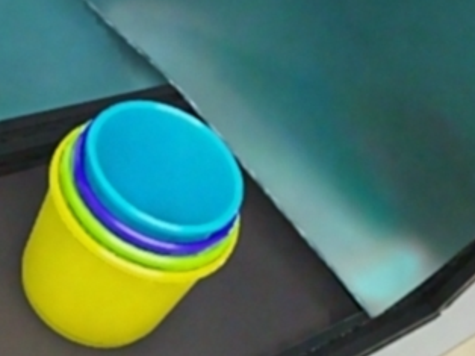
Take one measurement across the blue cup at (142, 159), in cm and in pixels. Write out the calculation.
Actual size ≈ 6.7 cm
Opposite edges: (91, 125), (231, 218)
Size in the image = √((231 − 91)² + (218 − 125)²) = 168 px
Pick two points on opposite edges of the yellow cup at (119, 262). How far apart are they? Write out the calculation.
Actual size ≈ 6.9 cm
Opposite edges: (41, 212), (178, 300)
Size in the image = √((178 − 41)² + (300 − 212)²) = 163 px
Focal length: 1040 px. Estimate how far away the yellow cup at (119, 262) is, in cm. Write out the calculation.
Depth = focal length × actual size ÷ size in the image = 1040 × 6.9 ÷ 163 = 44.0 cm
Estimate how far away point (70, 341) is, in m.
0.46
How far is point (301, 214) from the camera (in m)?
0.54
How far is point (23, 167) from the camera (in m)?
0.50
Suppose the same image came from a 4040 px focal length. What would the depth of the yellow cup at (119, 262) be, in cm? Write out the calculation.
Depth = focal length × actual size ÷ size in the image = 4040 × 6.9 ÷ 163 = 171.0 cm
